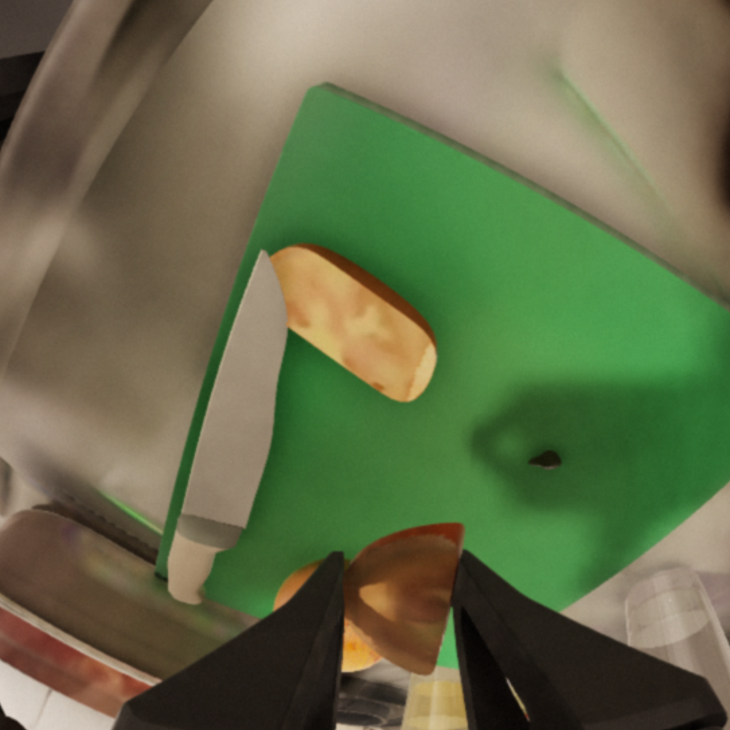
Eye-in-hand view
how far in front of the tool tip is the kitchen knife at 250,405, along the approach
7.6 cm
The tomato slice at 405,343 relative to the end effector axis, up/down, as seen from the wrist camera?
4.4 cm up
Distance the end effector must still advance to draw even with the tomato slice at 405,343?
5.3 cm
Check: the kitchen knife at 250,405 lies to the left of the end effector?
yep
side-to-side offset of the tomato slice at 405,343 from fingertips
0.4 cm to the right
